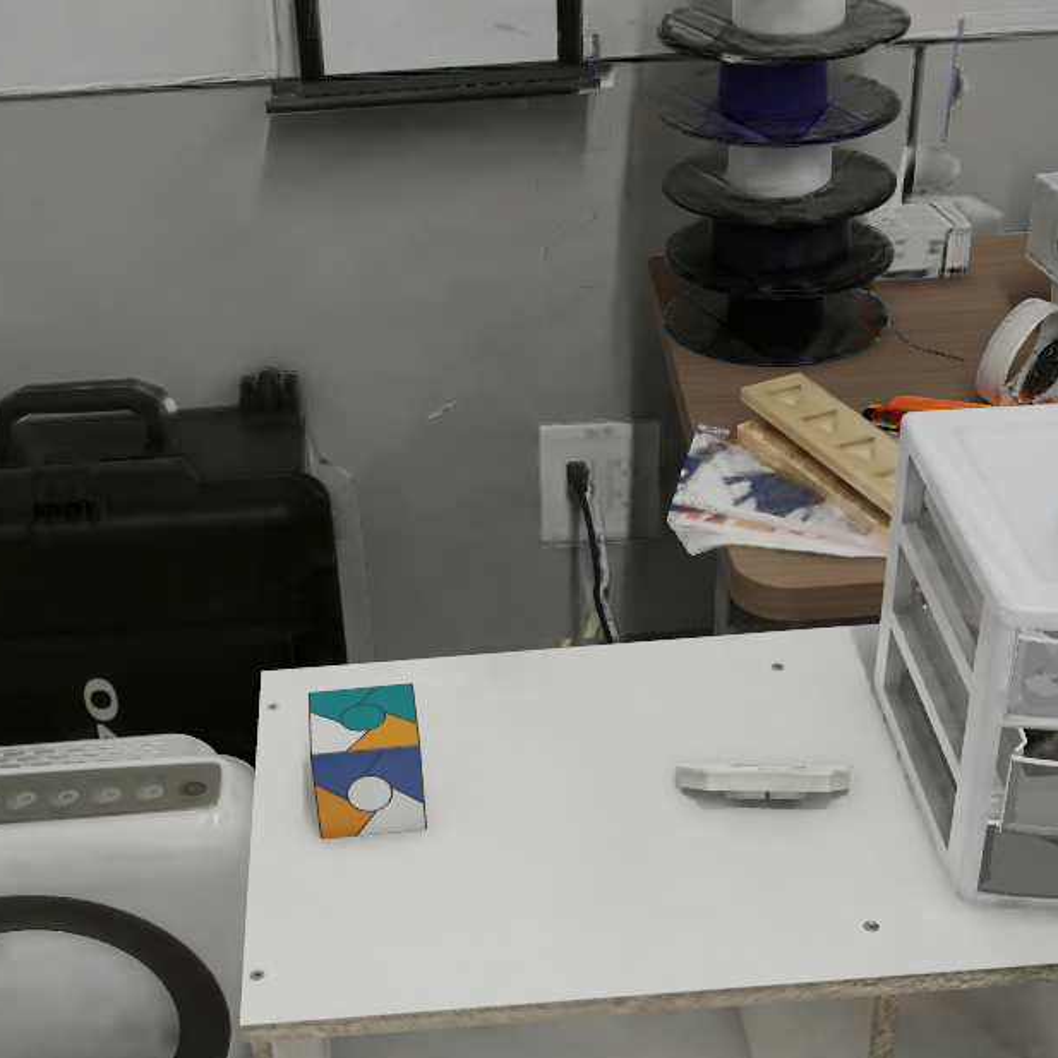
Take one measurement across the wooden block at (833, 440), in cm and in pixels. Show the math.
Actual size ~ 7.1 cm
Edge pixels: (800, 486), (855, 411)
Size in the image = sqrt((855 - 800)**2 + (486 - 411)**2) = 93 px
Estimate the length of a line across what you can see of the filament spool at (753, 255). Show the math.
Actual size ~ 20.2 cm
Edge pixels: (670, 265), (889, 240)
Size in the image = sqrt((889 - 670)**2 + (265 - 240)**2) = 220 px
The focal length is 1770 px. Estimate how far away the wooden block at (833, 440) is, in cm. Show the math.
Distance from the camera = focal length * actual size / size in the image = 1770 * 7.1 / 93 = 135.1 cm
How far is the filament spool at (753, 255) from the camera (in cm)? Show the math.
Distance from the camera = focal length * actual size / size in the image = 1770 * 20.2 / 220 = 162.5 cm
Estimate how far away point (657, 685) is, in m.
1.04
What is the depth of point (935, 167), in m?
1.75
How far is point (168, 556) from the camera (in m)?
1.74
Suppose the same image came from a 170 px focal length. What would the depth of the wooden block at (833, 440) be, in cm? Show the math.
Distance from the camera = focal length * actual size / size in the image = 170 * 7.1 / 93 = 13.0 cm
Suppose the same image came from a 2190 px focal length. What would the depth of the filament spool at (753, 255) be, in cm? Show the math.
Distance from the camera = focal length * actual size / size in the image = 2190 * 20.2 / 220 = 201.1 cm
